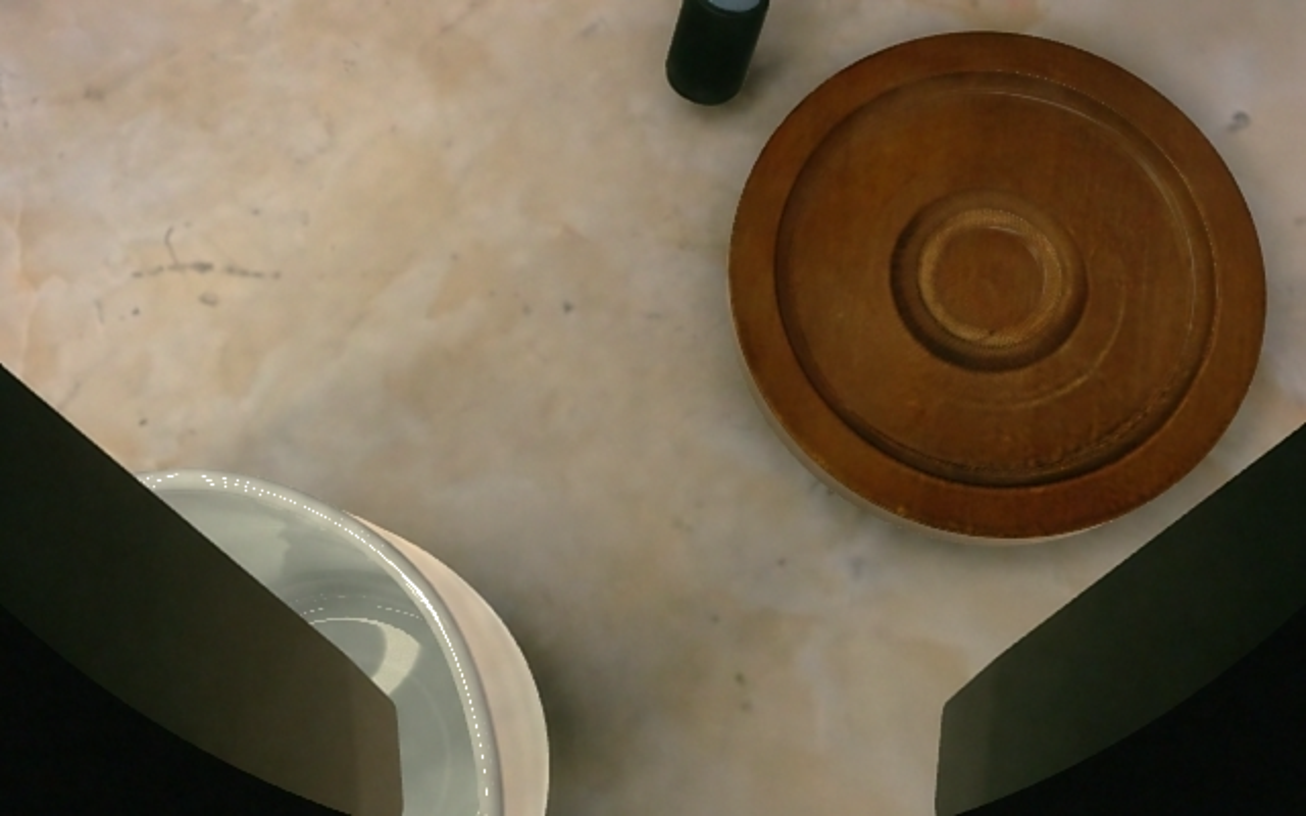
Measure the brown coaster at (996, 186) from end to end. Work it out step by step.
Real size ≈ 11.1 cm
Opposite edges: (724, 287), (1267, 287)
Size in pixels = 1267 - 724 = 543 px
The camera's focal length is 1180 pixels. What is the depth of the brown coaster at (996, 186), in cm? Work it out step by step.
Distance = focal length × real size / size in pixels = 1180 × 11.1 / 543 = 24.1 cm
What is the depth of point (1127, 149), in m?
0.253
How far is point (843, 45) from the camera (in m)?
0.270
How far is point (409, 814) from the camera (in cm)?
22.9
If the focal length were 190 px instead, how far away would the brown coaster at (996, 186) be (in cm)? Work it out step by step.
Distance = focal length × real size / size in pixels = 190 × 11.1 / 543 = 3.9 cm
